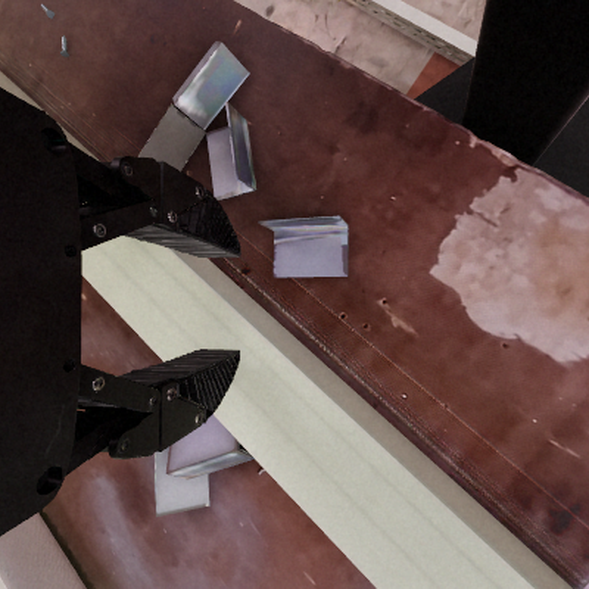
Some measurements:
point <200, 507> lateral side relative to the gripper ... left
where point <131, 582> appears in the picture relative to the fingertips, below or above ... below
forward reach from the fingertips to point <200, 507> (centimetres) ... 5
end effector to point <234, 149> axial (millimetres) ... 30
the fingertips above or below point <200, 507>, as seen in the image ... above
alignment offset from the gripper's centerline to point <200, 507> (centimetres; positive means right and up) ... -4, -16
